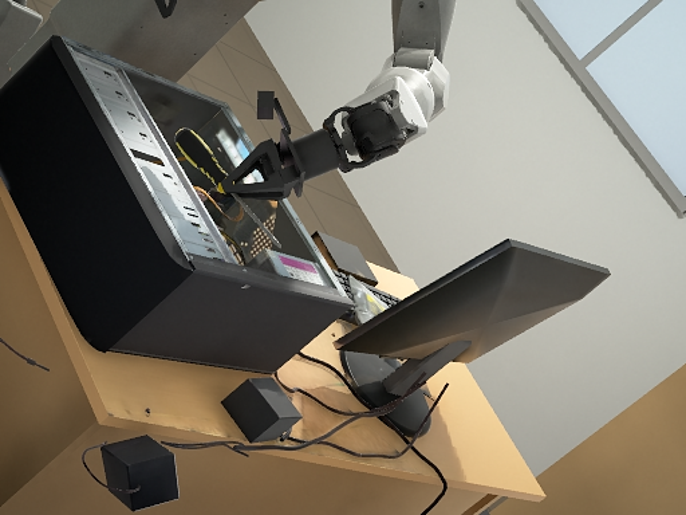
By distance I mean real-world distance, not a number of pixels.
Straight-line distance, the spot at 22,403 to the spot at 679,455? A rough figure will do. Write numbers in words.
One hundred ninety-six centimetres.
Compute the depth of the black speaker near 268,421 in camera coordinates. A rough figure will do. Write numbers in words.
One hundred eighty-seven centimetres.
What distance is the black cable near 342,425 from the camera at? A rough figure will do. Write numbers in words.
Two hundred thirteen centimetres.
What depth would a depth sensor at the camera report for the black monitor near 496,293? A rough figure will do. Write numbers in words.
Two hundred twelve centimetres.
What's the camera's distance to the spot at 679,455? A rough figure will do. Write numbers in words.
Three hundred thirty centimetres.
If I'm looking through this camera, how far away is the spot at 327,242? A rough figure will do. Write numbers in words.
Two hundred fifty-nine centimetres.
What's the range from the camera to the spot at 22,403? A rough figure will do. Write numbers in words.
One hundred seventy-eight centimetres.
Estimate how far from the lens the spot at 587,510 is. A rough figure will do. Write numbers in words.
Three hundred forty centimetres.
